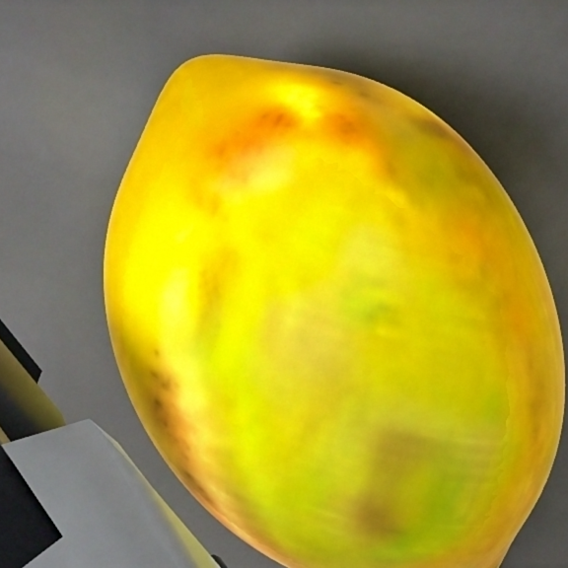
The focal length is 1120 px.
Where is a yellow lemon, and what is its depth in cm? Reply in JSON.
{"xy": [239, 297], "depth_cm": 14.2}
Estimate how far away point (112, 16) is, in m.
0.200
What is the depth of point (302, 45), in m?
0.197
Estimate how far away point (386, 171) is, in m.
0.147
